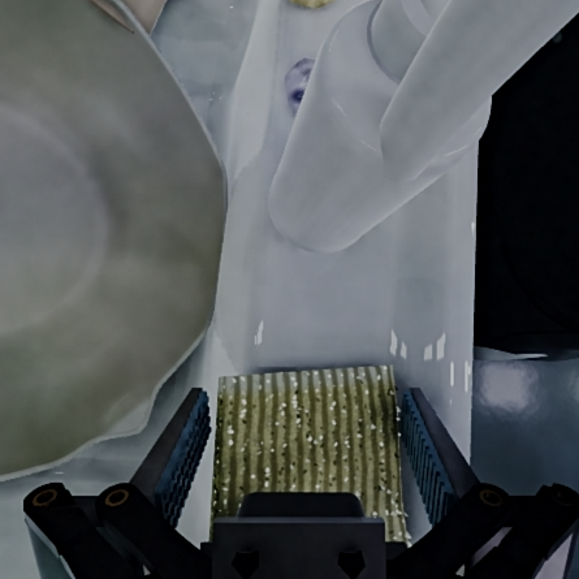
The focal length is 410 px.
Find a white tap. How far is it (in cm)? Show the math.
Location: (376, 98)
Edges: (340, 16), (481, 135)
Apparent size = sqrt((481 - 340)^2 + (135 - 16)^2) = 185 px
True size: about 4.9 cm
Distance from the camera = focal length * true size / apparent size = 410 * 4.9 / 185 = 10.9 cm
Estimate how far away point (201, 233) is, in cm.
32.5
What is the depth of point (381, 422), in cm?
18.7
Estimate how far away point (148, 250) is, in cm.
34.1
